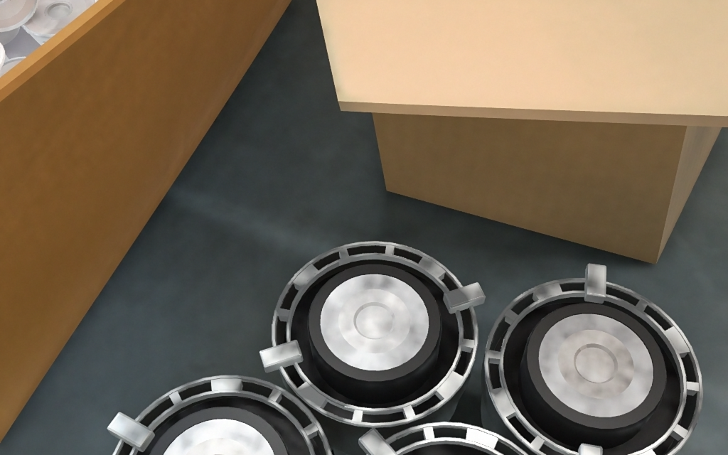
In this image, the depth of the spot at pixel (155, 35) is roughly 10.3 inches.
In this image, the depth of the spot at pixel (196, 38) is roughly 11.7 inches.
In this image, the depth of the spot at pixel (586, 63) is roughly 6.7 inches.
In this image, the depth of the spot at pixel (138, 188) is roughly 12.8 inches.
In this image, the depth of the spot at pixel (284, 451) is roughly 8.9 inches.
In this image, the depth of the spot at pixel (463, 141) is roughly 12.6 inches.
